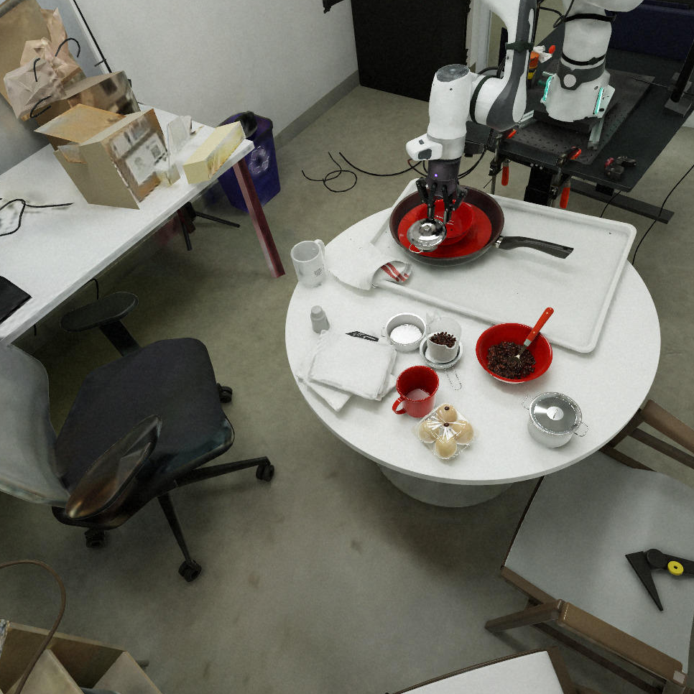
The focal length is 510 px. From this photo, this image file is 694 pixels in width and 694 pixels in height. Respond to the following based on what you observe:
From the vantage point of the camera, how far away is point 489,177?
2.71m

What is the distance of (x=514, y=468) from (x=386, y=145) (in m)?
2.43

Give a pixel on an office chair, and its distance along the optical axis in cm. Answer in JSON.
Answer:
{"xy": [118, 431], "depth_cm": 148.4}

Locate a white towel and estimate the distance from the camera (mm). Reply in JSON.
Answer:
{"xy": [357, 263], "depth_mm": 1389}

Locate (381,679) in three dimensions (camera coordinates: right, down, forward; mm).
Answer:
(98, 953, 1460)

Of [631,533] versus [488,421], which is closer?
[488,421]

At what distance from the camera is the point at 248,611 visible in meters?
1.61

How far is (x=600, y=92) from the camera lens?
1414 millimetres

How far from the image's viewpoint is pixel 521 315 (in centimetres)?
126.6

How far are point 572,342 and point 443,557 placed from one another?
838 millimetres

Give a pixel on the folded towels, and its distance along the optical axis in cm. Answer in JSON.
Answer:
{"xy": [340, 357], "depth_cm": 117.4}

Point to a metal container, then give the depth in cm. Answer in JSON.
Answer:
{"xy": [409, 332], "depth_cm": 128.1}

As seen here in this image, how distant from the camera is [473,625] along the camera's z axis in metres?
1.51

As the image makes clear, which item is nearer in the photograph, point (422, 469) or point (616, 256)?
point (422, 469)

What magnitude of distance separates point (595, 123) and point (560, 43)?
0.59 meters

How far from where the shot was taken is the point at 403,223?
148.4cm

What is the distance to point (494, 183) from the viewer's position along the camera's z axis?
1637mm

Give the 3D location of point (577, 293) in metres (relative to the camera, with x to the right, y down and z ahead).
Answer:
(0.575, -0.133, 1.282)

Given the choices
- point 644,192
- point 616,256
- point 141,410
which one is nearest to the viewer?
point 616,256

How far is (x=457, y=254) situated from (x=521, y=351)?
0.35 meters

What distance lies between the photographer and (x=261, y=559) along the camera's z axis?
5.582 ft
